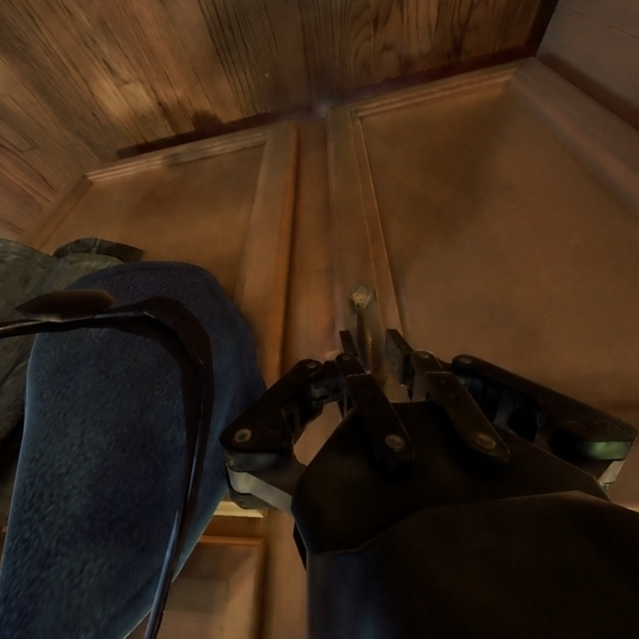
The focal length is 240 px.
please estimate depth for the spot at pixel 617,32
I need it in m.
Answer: 0.269 metres
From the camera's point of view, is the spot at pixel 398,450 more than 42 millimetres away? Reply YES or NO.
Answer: YES
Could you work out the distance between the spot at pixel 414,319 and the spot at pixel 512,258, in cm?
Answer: 10.6 centimetres
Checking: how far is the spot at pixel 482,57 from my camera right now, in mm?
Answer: 454 millimetres
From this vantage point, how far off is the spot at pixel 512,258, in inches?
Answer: 8.2 inches
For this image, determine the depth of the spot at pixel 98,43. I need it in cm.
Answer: 43.5 centimetres
